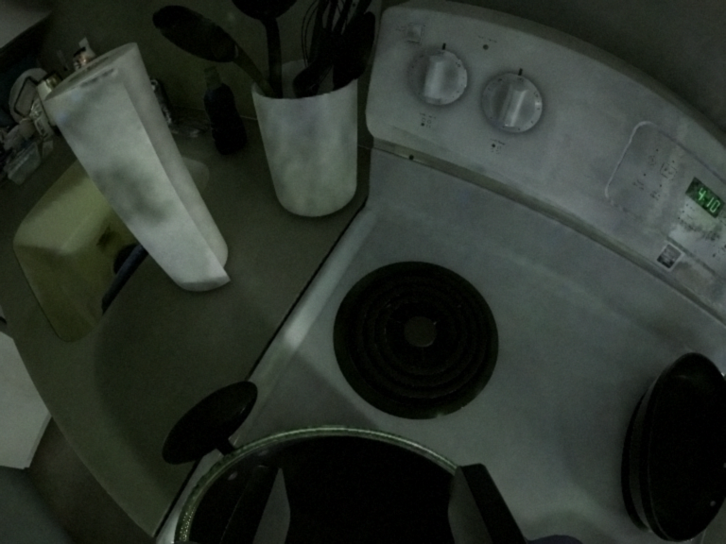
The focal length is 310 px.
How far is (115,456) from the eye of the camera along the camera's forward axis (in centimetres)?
24.6

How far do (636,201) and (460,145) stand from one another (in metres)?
0.195

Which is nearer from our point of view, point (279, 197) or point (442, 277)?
point (442, 277)

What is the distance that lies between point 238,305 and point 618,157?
0.439m

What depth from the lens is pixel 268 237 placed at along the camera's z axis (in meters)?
0.407

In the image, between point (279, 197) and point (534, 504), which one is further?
point (279, 197)

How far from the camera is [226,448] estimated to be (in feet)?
0.629

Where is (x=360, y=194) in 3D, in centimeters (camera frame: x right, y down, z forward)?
(-0.3, -11.4, 44.9)

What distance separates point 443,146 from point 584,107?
0.488 ft

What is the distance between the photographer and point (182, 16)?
209mm

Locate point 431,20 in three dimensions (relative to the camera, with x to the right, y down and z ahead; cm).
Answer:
(6.3, -23.0, 21.8)

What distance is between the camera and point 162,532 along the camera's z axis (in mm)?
207

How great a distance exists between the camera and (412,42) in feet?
0.783

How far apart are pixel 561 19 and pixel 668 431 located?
53.3 cm

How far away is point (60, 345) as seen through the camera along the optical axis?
1.012 ft

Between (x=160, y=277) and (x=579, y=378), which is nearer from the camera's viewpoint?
(x=579, y=378)

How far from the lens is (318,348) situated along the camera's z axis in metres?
0.341
